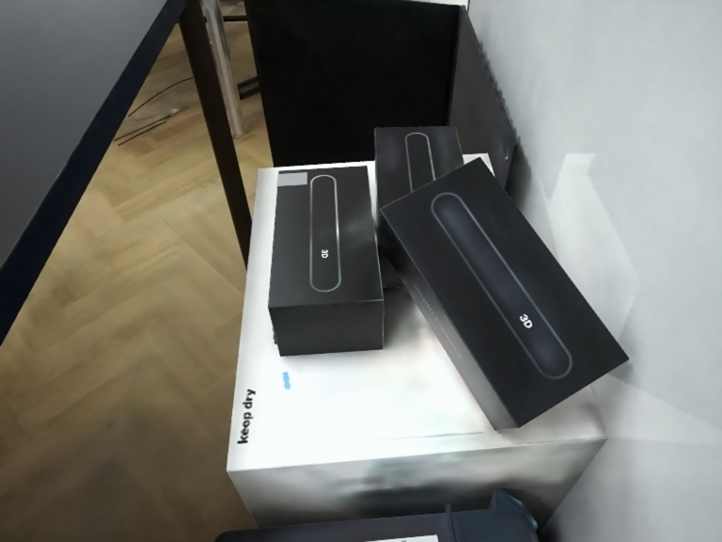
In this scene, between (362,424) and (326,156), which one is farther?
(326,156)

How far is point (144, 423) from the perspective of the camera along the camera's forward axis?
1.039 m

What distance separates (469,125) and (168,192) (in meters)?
1.059

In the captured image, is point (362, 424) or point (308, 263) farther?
point (308, 263)

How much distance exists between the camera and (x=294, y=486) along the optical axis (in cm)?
45.2

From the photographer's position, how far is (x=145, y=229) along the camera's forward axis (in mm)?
1453

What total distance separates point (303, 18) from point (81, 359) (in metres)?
0.886

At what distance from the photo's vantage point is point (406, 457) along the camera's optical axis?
0.426 meters

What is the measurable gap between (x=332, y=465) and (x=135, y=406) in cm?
79.1

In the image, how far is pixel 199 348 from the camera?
1.164 m

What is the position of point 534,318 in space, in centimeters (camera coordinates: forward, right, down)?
(39.0, 13.3, 3.6)

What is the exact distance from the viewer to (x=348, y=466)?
0.429 metres

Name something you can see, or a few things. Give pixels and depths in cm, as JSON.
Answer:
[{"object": "black box", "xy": [336, 254], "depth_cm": 47.9}]

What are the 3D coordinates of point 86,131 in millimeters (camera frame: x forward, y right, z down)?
(397, -215, -109)

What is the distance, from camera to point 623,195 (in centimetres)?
39.8

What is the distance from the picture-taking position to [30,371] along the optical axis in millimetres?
1133

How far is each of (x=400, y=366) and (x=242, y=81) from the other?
1871mm
